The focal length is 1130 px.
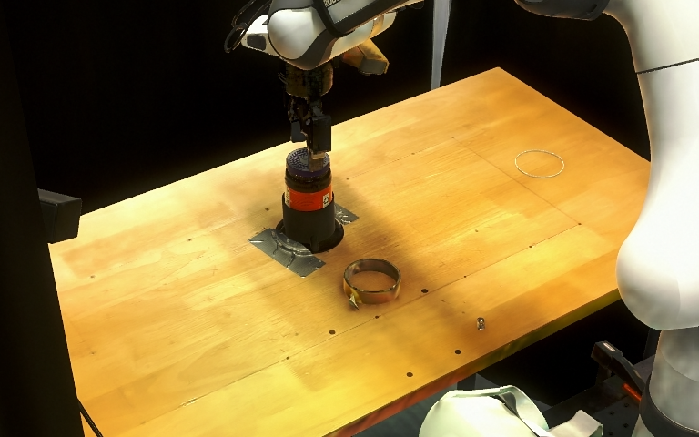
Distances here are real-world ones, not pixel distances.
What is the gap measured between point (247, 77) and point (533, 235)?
70.8cm

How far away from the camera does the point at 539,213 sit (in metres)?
1.789

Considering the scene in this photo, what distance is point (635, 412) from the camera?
1452mm

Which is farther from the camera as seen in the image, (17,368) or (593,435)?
(593,435)

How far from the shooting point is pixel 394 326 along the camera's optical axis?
1.575m

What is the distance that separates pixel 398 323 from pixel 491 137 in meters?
0.512

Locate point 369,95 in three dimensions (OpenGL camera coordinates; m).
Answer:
(0.043, 0.258, -2.371)

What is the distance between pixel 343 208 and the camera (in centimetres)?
179.6

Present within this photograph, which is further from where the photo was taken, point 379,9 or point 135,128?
point 135,128

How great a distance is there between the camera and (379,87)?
2.367 m

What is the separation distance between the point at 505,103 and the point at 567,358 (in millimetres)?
658

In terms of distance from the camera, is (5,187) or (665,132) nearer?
(5,187)

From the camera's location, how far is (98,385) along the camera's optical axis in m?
1.478

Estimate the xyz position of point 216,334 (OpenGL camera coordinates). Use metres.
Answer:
(-0.183, -0.159, -1.558)

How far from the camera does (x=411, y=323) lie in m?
1.580

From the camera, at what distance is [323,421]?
1430 mm

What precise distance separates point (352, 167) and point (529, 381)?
0.880m
